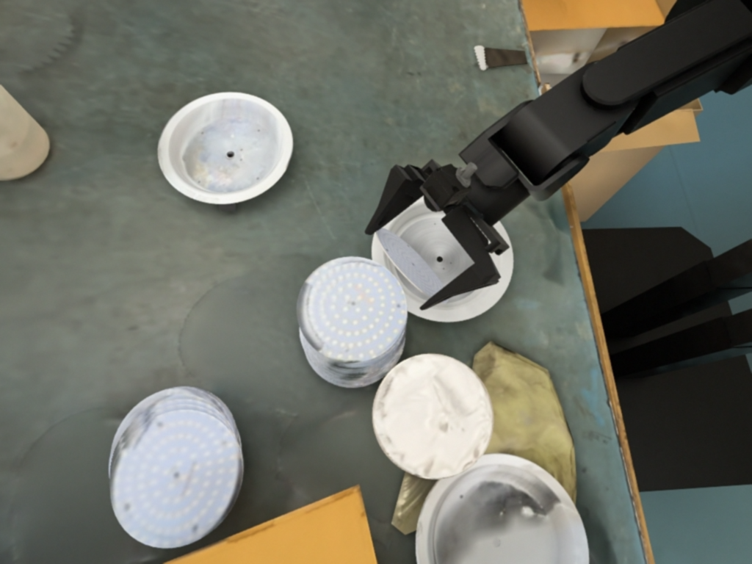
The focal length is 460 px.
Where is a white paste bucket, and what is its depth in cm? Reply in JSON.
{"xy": [445, 405], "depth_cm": 41.7}
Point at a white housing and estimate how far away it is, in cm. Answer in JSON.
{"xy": [248, 158], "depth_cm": 59.6}
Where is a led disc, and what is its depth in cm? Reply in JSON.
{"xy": [158, 464], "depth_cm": 39.6}
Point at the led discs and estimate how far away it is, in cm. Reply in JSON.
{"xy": [158, 402], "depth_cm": 42.8}
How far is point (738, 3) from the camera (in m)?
0.376
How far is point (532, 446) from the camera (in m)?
0.487
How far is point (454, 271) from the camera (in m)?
0.558
